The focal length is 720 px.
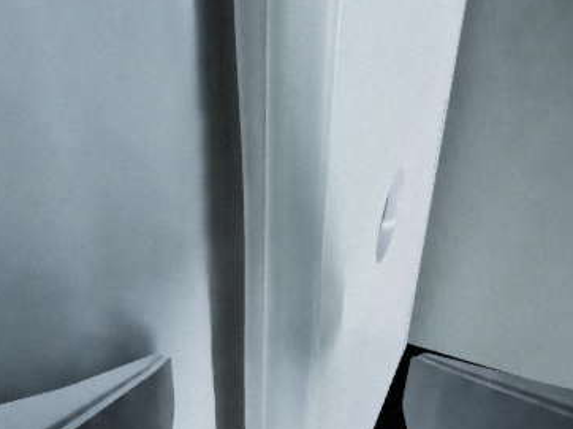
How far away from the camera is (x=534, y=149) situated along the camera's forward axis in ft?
0.61

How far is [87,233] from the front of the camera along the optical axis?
0.276 ft

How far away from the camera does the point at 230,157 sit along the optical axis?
0.12m

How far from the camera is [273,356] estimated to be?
115 mm

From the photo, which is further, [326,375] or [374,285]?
[374,285]

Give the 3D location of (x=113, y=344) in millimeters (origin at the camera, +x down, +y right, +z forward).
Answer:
(18, -24, 97)

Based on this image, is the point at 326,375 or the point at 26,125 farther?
the point at 326,375

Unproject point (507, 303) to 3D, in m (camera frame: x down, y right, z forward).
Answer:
(0.026, 0.065, 0.216)

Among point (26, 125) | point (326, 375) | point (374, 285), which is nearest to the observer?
point (26, 125)

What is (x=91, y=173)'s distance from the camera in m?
0.08

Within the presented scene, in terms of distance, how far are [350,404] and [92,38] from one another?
109 millimetres

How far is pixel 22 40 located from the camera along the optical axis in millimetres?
65

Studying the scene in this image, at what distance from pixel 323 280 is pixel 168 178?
0.089 feet

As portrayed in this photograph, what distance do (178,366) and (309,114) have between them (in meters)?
0.06

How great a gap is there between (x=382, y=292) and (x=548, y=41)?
0.07 metres

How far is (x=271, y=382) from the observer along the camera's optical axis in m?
0.12

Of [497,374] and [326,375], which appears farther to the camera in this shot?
[326,375]

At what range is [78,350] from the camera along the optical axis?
0.291ft

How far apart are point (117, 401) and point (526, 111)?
5.67 inches

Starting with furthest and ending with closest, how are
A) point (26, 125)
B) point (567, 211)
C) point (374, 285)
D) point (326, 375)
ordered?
point (567, 211) > point (374, 285) > point (326, 375) > point (26, 125)

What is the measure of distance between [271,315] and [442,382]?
0.03 meters

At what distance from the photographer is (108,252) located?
0.09m

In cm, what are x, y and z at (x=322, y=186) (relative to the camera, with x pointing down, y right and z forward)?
(-0.4, 0.5, 9.3)
